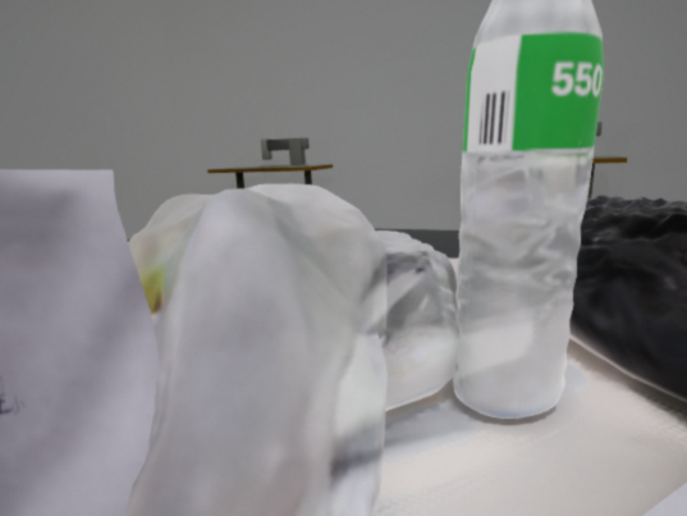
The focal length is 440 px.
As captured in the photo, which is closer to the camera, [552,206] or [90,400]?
[90,400]

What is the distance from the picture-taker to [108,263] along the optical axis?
0.487 feet

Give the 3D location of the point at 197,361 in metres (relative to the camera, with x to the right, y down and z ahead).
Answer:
(-0.034, 0.024, 0.100)

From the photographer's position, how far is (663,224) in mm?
271

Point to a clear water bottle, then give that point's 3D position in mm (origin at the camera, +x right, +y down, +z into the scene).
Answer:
(500, 324), at (70, 30, 194)

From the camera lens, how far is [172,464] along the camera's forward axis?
0.273 ft

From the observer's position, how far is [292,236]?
15.4 cm

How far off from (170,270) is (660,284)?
0.25 metres

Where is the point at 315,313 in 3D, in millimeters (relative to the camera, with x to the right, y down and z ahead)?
(-9, 17, 137)

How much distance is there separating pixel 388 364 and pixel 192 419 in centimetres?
11.6

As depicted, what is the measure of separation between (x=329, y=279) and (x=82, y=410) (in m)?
0.09

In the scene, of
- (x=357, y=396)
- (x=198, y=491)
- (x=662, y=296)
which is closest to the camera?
(x=198, y=491)

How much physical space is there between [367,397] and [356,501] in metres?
0.04

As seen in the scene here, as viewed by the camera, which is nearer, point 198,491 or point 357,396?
point 198,491

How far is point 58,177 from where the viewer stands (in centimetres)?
16.3

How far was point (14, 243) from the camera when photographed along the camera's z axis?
0.454 ft

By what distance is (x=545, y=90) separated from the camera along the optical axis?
6.62 inches

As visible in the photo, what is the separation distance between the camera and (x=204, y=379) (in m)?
0.10
